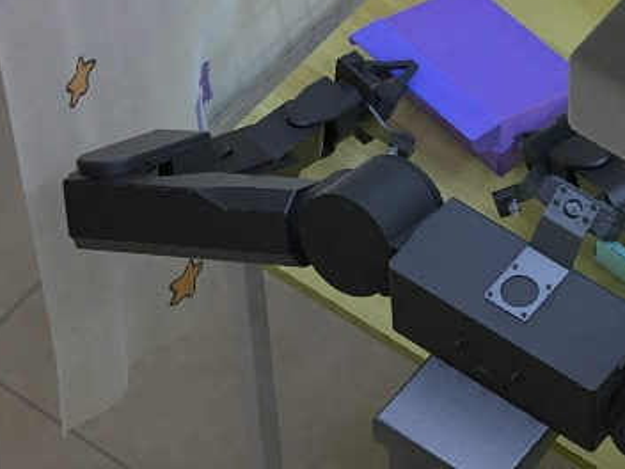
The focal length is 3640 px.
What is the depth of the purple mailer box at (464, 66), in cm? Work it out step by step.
True span ≈ 16.4 cm
Opposite edges: (424, 113), (509, 14)
Apparent span = √((509 - 424)² + (113 - 14)²) = 130 px
Depth = focal length × true span / apparent span = 3640 × 16.4 / 130 = 459.2 cm
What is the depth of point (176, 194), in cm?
391.1
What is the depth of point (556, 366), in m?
3.632
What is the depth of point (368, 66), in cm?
432.5
